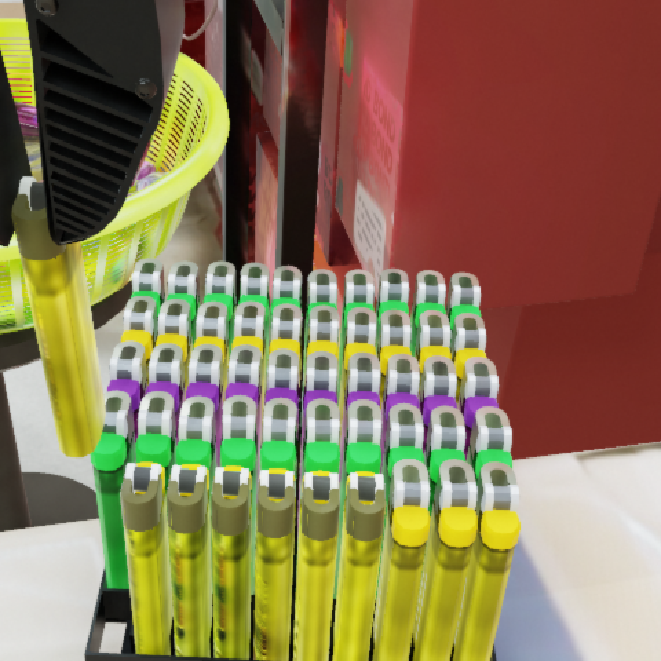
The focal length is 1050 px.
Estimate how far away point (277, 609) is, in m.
0.296
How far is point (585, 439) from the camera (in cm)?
106.8
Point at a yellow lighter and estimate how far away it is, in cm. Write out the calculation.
Location: (273, 530)
Edges: (255, 563), (293, 565)
Span in pixels = sqrt((293 - 255)^2 + (565 - 563)^2) = 38 px
True span: about 1.1 cm
Depth = focal length * true span / span in pixels = 1050 * 1.1 / 38 = 30.4 cm
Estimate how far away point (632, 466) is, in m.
0.408
